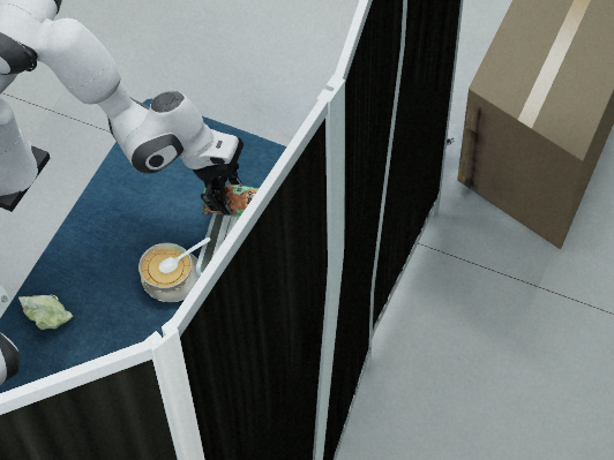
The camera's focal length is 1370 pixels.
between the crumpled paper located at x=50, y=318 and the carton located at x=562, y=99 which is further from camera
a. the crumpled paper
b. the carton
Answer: b.
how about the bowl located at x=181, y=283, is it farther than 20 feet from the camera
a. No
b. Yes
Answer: a.
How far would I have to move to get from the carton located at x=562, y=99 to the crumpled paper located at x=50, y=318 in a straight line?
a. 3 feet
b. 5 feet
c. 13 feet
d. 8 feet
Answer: b.
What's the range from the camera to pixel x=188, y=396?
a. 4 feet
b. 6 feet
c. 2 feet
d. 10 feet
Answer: b.
